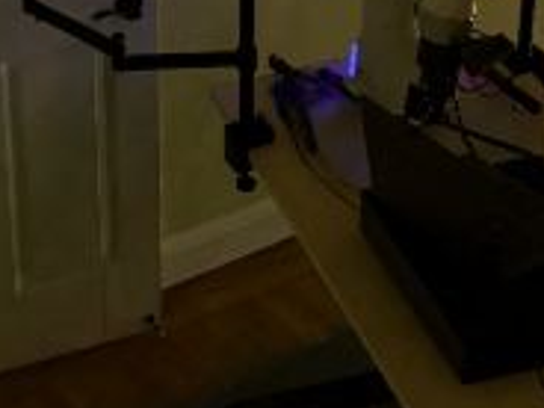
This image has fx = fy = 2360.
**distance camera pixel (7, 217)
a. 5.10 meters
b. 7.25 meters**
a

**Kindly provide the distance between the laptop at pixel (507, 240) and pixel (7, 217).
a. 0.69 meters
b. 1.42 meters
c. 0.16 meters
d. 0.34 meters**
b

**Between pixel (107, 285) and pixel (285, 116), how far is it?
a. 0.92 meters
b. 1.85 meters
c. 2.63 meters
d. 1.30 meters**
a

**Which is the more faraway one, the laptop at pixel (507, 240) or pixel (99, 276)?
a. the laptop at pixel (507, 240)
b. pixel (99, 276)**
b

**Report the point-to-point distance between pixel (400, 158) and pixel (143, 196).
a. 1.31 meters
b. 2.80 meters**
a

